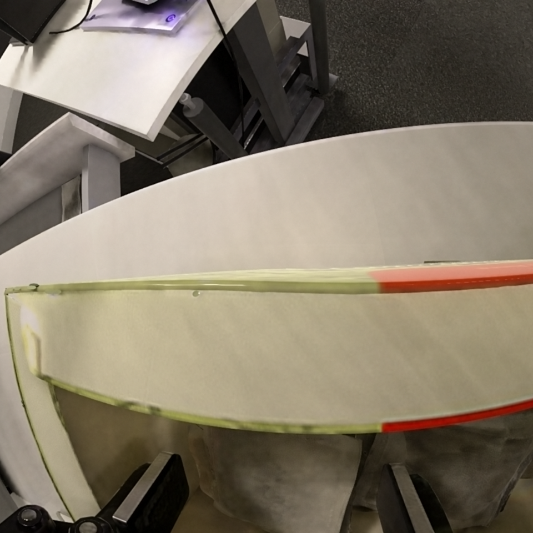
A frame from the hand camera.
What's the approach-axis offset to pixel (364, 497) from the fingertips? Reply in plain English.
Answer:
Close to 0.018 metres.
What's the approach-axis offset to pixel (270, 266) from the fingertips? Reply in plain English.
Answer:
Close to 0.078 metres.
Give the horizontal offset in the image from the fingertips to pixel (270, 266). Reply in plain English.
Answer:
About 0.011 metres left.
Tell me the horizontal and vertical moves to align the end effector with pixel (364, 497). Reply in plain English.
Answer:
Correction is 0.036 metres right and 0.035 metres down.
